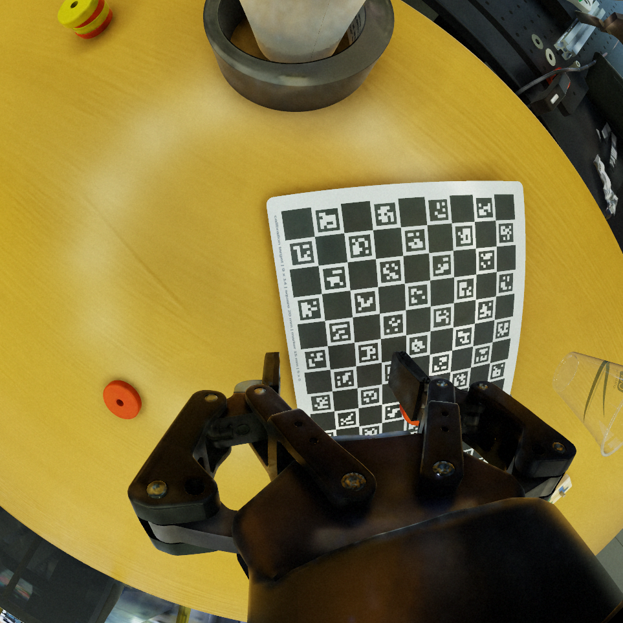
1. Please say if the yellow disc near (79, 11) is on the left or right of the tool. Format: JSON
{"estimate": "left"}
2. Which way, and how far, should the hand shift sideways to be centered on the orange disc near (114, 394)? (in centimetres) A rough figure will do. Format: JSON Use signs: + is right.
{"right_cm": -18}
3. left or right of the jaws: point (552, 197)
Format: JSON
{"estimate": "right"}
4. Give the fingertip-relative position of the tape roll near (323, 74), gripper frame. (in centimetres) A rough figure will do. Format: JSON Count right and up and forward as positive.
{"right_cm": -1, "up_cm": 16, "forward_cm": 2}
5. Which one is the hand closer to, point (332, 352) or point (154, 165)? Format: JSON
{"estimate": "point (332, 352)"}
